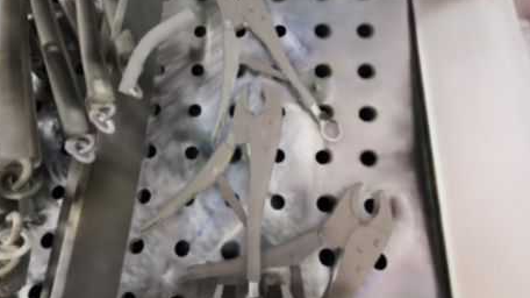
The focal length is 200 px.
Q: how far left-right is the brownish-grey pliers at (343, 235) relative to the hand
A. 3.5 inches right
B. 3.5 inches left
A: A
Q: What's the move from fingertips to the open grey pliers at (258, 132), per gripper axis?
A. 0.3 inches right / 5.0 inches up / 2.3 inches forward
B. 0.3 inches right / 5.0 inches down / 2.3 inches forward
A: A
Q: Compute the left/right, up/down and forward/back components of the move to the point at (106, 78), in the hand frame.
A. 4.7 inches right / 6.5 inches up / 0.3 inches forward
B. 4.7 inches left / 6.5 inches up / 0.3 inches forward
C. 4.7 inches right / 6.5 inches down / 0.3 inches forward
D. 4.7 inches left / 6.5 inches down / 0.3 inches forward
A: B
